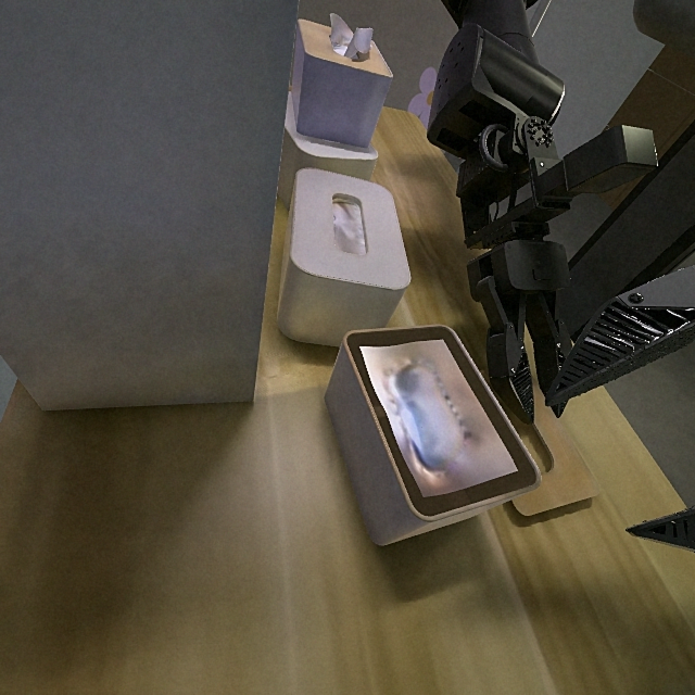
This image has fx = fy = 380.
Q1. I want to know how far the spot at (153, 52) is from the cream tissue box near (316, 316).
1. 9 inches
2. 6 inches
A1. 1

Q2. I want to know how far the white tissue near (340, 29) is from the spot at (87, 275).
1. 18 inches
2. 39 inches
3. 9 inches
4. 4 inches
A2. 1

Q3. I want to know how far the spot at (620, 324) is from the spot at (404, 15).
1. 21 inches
2. 12 inches
3. 36 inches
A3. 3

Q4. I want to know how far the spot at (463, 494) is from the spot at (153, 226).
1. 11 inches
2. 7 inches
3. 2 inches
4. 4 inches
A4. 1

Q5. What's the camera depth reading for the cream tissue box near (316, 316)?
1. 14 inches
2. 29 inches
A5. 1

Q6. Report the depth value at the white tissue near (340, 29).
1. 9 inches
2. 4 inches
3. 18 inches
A6. 3

